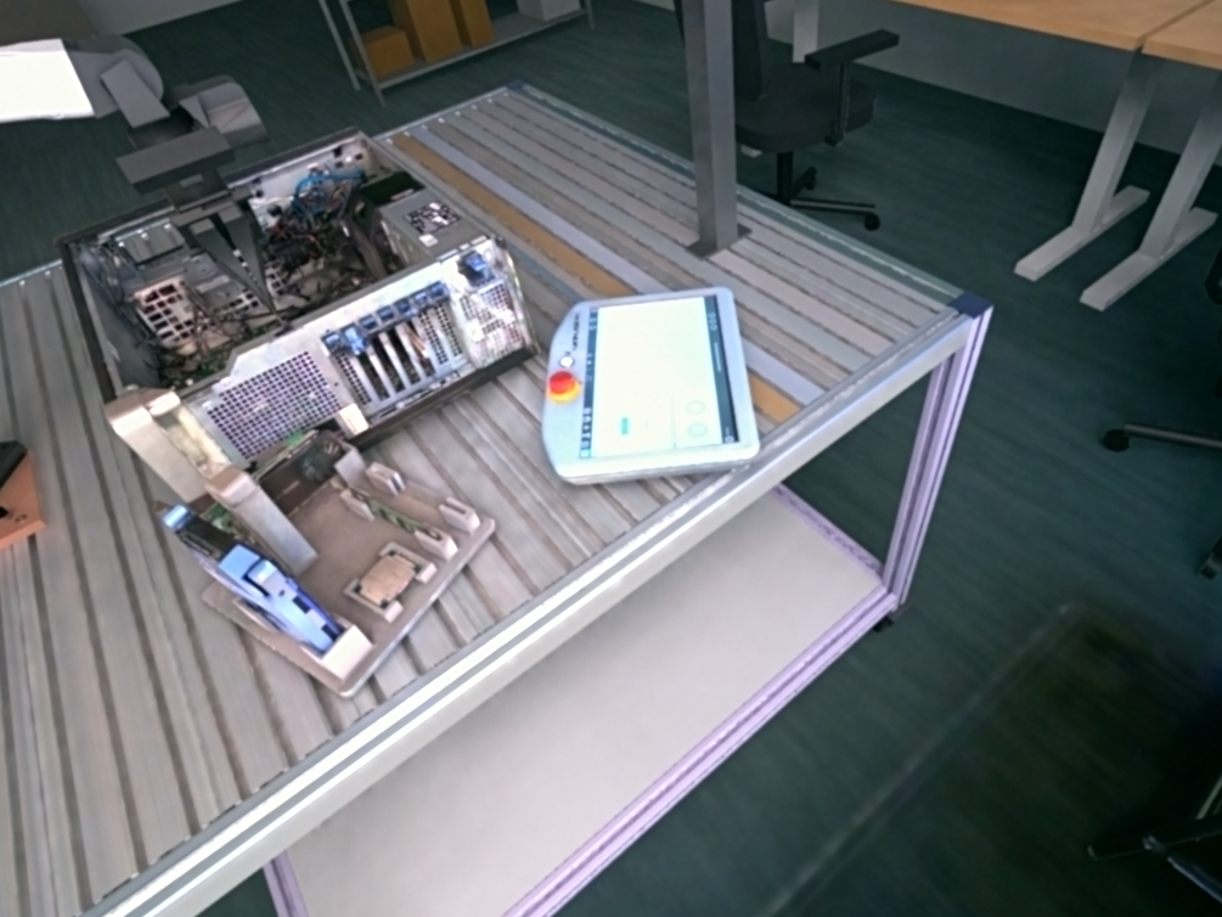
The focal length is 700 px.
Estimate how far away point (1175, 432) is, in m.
1.615
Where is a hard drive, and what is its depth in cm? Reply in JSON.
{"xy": [230, 560], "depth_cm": 52.9}
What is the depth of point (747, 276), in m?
0.975
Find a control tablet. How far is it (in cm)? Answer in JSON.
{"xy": [682, 384], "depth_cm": 78.7}
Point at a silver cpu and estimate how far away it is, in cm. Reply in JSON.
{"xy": [390, 566], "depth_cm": 67.9}
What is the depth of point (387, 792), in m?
1.220
